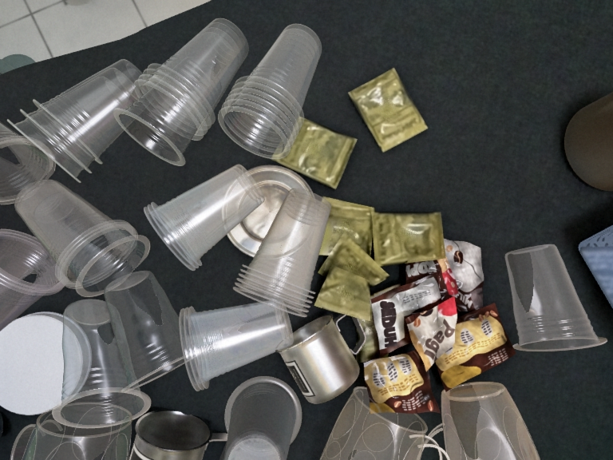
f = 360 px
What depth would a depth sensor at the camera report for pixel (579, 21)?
around 37.2 cm
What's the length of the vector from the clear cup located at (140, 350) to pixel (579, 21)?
around 52.6 cm
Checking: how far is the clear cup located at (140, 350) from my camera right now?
around 27.4 cm
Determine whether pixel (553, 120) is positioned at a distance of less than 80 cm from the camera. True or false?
true
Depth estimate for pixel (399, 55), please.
around 36.1 cm
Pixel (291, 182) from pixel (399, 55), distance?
around 17.2 cm
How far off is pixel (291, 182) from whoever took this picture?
around 34.1 cm
